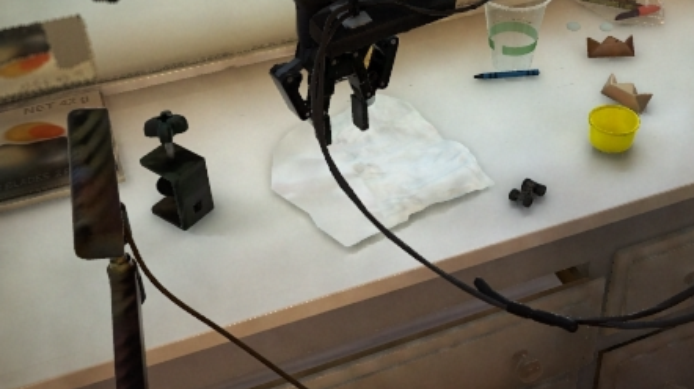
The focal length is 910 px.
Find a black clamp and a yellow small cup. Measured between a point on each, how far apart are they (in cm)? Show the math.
Black clamp: at (181, 187), depth ≈ 94.3 cm
Yellow small cup: at (616, 126), depth ≈ 109.5 cm
Gap in the image plane ≈ 48.8 cm
Depth gap = 109.5 - 94.3 = 15.2 cm
Straight-line distance = √(gap in the image plane² + depth gap²) = √(48.8² + 15.2²) = 51.1 cm
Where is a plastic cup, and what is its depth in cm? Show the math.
Pixel: (517, 13)
Edges: (485, 13), (539, 31)
Size in pixels = √((539 - 485)² + (31 - 13)²) = 57 px
True size ≈ 7.4 cm
Depth = focal length × true size / size in pixels = 910 × 7.4 / 57 = 118.1 cm
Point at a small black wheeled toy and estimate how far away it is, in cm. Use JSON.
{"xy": [539, 189], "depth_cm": 100.1}
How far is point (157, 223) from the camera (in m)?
0.983
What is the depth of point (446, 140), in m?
1.090
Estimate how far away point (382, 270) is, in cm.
92.0
